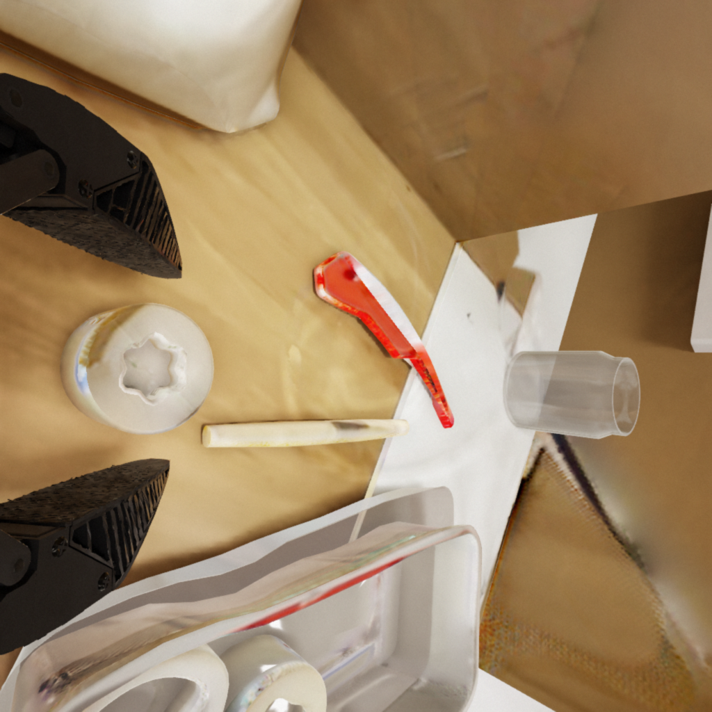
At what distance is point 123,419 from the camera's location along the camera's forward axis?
0.629 feet

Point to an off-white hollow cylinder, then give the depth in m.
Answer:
[133, 382], 0.206 m

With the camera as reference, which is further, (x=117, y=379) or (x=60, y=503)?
(x=117, y=379)

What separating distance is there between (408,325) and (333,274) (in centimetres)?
7.5

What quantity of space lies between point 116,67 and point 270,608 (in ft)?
0.773

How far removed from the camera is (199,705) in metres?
0.209

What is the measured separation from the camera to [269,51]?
219 millimetres

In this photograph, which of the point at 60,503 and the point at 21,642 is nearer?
the point at 21,642

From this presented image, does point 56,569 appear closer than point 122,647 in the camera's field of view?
Yes

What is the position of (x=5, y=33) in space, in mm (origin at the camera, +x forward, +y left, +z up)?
(185, 137, 126)

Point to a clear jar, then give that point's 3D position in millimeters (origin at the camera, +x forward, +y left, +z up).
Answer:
(545, 402), at (418, -166, -41)

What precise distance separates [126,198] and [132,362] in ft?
0.298

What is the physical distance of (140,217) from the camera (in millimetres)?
142

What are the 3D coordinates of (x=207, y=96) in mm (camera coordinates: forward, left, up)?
(208, 65, 114)

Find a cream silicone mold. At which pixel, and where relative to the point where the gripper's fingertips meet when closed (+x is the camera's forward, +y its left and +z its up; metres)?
[290, 676], offset (0.044, -0.042, -0.156)

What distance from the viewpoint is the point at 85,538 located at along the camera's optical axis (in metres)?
0.124

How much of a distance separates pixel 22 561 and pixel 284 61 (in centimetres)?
24.2

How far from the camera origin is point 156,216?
0.153 meters

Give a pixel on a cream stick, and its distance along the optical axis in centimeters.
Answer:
[311,431], 28.6 centimeters

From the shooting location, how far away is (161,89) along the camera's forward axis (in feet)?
0.686

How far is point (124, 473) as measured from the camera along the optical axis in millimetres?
162
